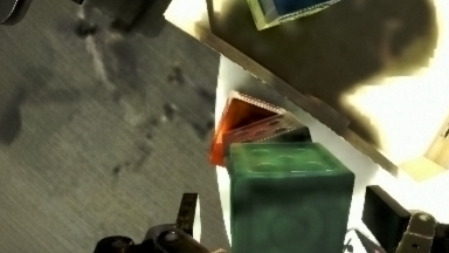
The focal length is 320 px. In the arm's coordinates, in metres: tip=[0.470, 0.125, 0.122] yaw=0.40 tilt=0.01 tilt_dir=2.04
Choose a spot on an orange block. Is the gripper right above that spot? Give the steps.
Orange block: at (244, 113)
Spot straight below the gripper: (274, 181)
Offset right in the picture: about -0.013 m
Offset up in the picture: about 0.031 m
Picture right, in the arm's axes = (cos(yaw), sin(yaw)) = (cos(0.40), sin(0.40)) = (0.921, 0.389)
Picture up, in the arm's axes = (-sin(yaw), cos(yaw)) = (-0.389, 0.921)
Move = offset right * picture right + offset up * picture up = -0.013 * (0.921, 0.389) + 0.031 * (-0.389, 0.921) = (-0.024, 0.023) m
New position = tip + move = (0.470, 0.125) + (-0.024, 0.023) = (0.446, 0.148) m
Length of the move = sqrt((-0.024)^2 + 0.023^2) = 0.033 m
Lined up (within 0.02 m)? 0.033 >= 0.02, so no
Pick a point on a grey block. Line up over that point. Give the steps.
Grey block: at (267, 132)
Spot straight below the gripper: (274, 181)
Offset right in the picture: about -0.002 m
Offset up in the picture: about 0.025 m
Picture right, in the arm's axes = (cos(yaw), sin(yaw)) = (cos(0.40), sin(0.40)) = (0.921, 0.389)
Picture up, in the arm's axes = (-sin(yaw), cos(yaw)) = (-0.389, 0.921)
Move = offset right * picture right + offset up * picture up = -0.002 * (0.921, 0.389) + 0.025 * (-0.389, 0.921) = (-0.012, 0.022) m
New position = tip + move = (0.470, 0.125) + (-0.012, 0.022) = (0.458, 0.147) m
Length of the move = sqrt((-0.012)^2 + 0.022^2) = 0.025 m
Lined up already (within 0.02 m)? 0.025 >= 0.02, so no
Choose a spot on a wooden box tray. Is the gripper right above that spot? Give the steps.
Wooden box tray: at (396, 29)
Spot straight below the gripper: (274, 181)
Offset right in the picture: about 0.141 m
Offset up in the picture: about 0.103 m
Picture right, in the arm's axes = (cos(yaw), sin(yaw)) = (cos(0.40), sin(0.40)) = (0.921, 0.389)
Picture up, in the arm's axes = (-sin(yaw), cos(yaw)) = (-0.389, 0.921)
Move = offset right * picture right + offset up * picture up = 0.141 * (0.921, 0.389) + 0.103 * (-0.389, 0.921) = (0.090, 0.150) m
New position = tip + move = (0.470, 0.125) + (0.090, 0.150) = (0.560, 0.275) m
Length of the move = sqrt(0.090^2 + 0.150^2) = 0.175 m
Lined up (within 0.02 m)? 0.175 >= 0.02, so no
